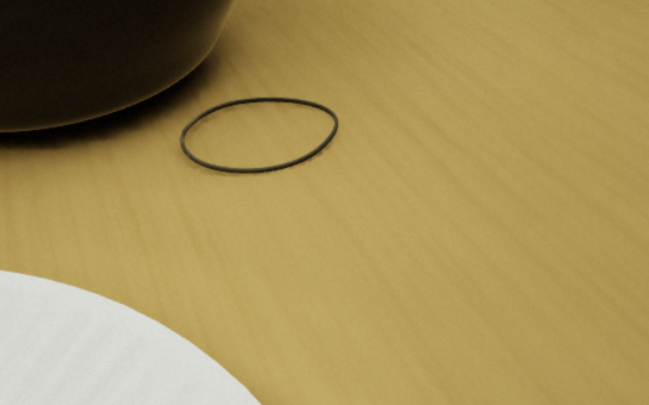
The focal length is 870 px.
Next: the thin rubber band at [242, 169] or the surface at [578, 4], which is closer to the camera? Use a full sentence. Of the thin rubber band at [242, 169] and the surface at [578, 4], nearest the camera position is the thin rubber band at [242, 169].
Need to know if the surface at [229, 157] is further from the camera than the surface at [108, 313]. yes
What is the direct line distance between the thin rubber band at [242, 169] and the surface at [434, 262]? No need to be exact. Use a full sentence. The real-world distance between the thin rubber band at [242, 169] and the surface at [434, 262] is approximately 7 centimetres.
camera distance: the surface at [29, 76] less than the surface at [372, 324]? no
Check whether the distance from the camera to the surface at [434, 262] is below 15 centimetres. no
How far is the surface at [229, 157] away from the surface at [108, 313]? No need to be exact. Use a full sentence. distance from the surface at [229, 157] to the surface at [108, 313] is roughly 10 centimetres
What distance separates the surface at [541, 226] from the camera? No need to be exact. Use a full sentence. The range from the camera to the surface at [541, 226] is 23 centimetres.
